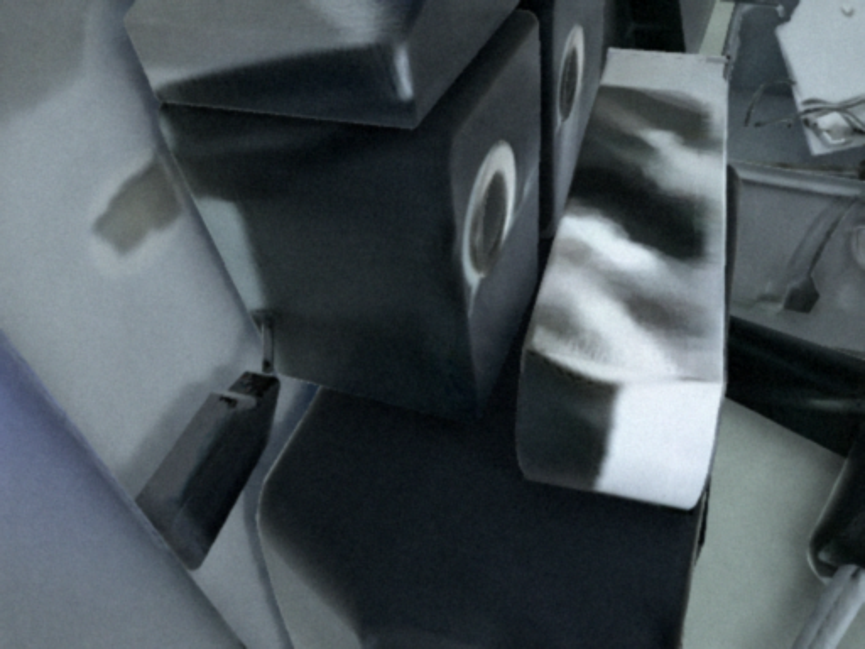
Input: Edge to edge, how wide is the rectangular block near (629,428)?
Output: Around 39 millimeters
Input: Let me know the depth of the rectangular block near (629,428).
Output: Around 166 millimeters
